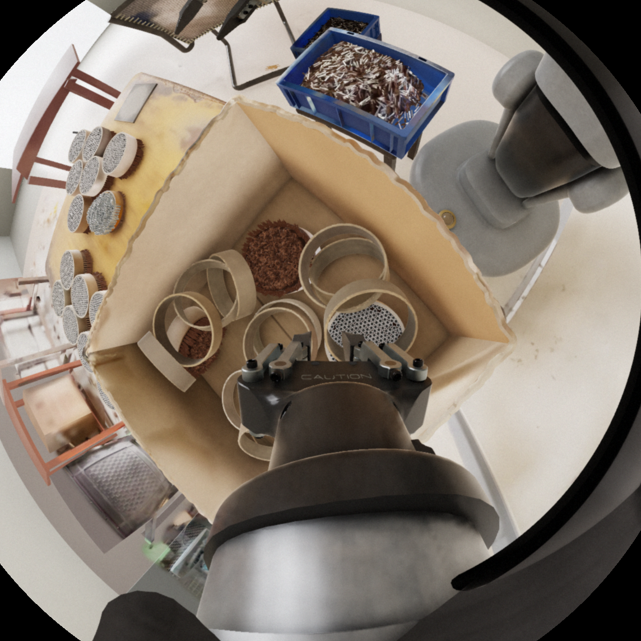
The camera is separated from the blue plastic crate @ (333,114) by 58.2 cm.
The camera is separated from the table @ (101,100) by 68.4 cm.
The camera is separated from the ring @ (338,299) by 23.4 cm.
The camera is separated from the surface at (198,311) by 34.2 cm.
